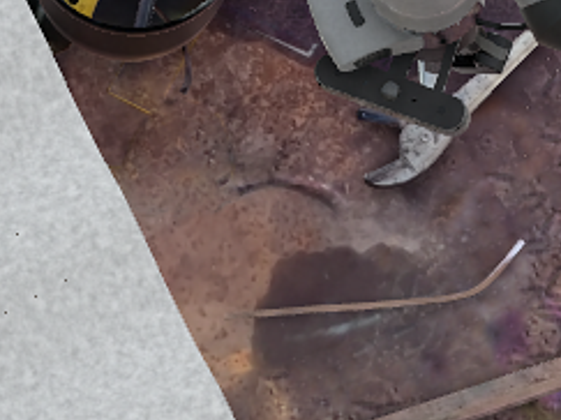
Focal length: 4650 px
The distance from the camera to pixel (319, 252) comes out to 3.71 meters.
The distance from the camera to pixel (412, 310) is 3.69 meters.
Pixel (442, 26) sits 3.45 meters from the camera.
